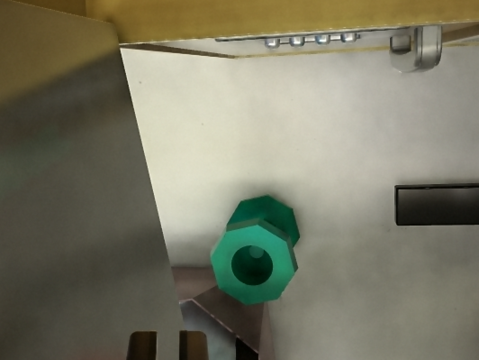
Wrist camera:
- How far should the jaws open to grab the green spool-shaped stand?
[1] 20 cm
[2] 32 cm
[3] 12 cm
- 3
